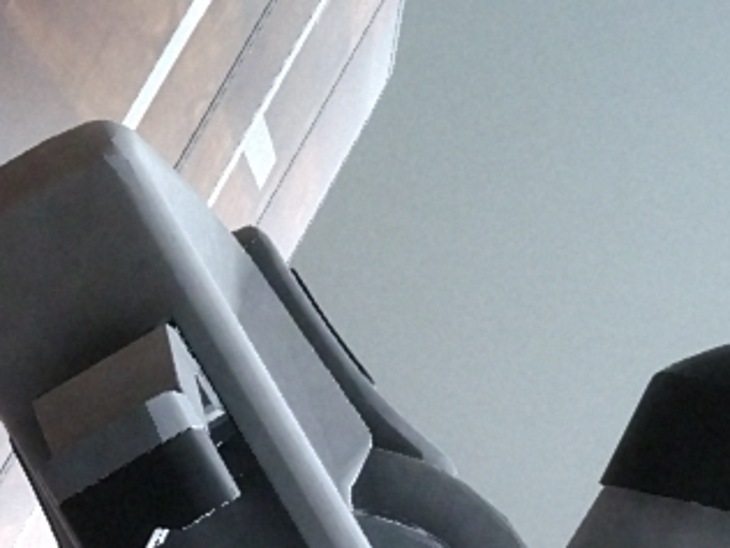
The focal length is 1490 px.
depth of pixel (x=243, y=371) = 21.6cm
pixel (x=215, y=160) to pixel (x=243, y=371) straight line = 66.6cm
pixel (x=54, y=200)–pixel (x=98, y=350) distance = 2.3cm
